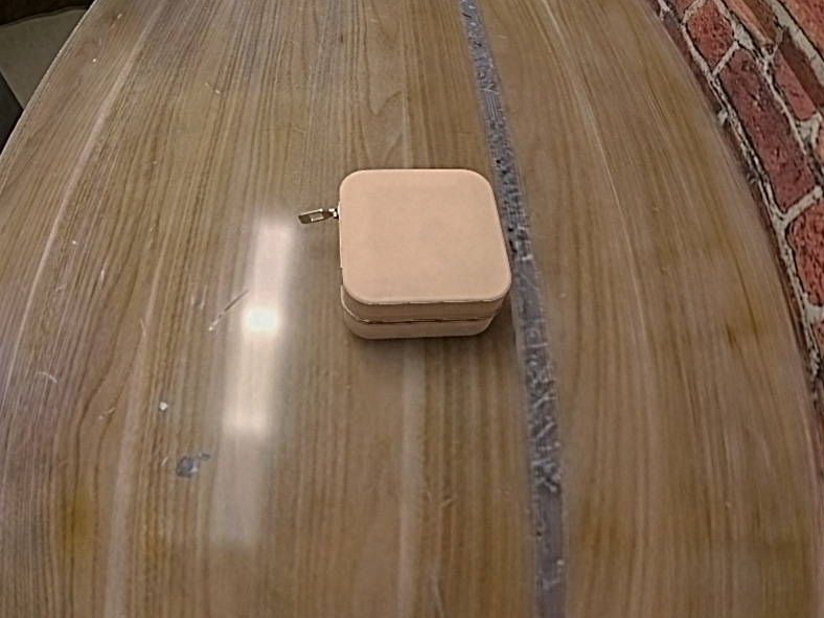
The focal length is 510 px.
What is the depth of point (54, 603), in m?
0.261
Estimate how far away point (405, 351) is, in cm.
32.1
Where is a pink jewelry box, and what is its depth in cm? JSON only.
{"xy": [405, 241], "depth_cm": 29.0}
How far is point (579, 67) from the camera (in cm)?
43.2
